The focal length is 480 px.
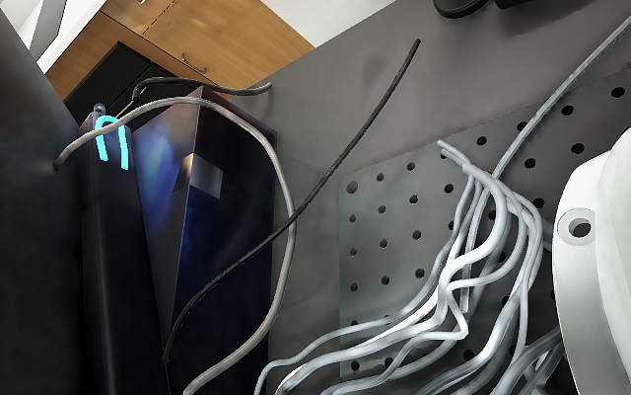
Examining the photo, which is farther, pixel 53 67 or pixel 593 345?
pixel 53 67

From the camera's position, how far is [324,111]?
44.1 cm

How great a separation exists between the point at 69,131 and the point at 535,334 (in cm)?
39.6

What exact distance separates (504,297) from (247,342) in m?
0.14

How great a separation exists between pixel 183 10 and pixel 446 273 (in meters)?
1.57

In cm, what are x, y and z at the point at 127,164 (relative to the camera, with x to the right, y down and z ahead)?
(-16.4, -2.9, 42.3)

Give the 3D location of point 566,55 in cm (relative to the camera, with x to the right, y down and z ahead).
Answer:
(15.8, -8.9, 30.5)

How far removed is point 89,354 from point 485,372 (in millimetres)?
228

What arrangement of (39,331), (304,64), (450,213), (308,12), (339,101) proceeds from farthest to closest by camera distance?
(308,12) → (304,64) → (339,101) → (450,213) → (39,331)

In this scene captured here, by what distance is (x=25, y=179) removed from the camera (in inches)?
11.99

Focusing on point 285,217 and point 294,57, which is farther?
point 294,57

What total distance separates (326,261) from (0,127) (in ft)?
0.77

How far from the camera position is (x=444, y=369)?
0.881ft

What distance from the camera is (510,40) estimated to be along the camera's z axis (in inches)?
13.24

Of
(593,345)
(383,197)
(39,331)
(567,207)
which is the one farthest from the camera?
(383,197)

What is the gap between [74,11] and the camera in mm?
1643

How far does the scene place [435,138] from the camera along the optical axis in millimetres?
349

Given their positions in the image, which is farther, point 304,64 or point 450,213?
point 304,64

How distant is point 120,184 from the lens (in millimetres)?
401

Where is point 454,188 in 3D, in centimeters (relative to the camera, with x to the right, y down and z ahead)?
(8.7, -0.6, 30.5)

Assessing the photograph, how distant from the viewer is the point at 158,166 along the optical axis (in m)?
0.41

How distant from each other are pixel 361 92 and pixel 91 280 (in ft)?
0.85

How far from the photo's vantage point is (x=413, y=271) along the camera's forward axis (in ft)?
0.99
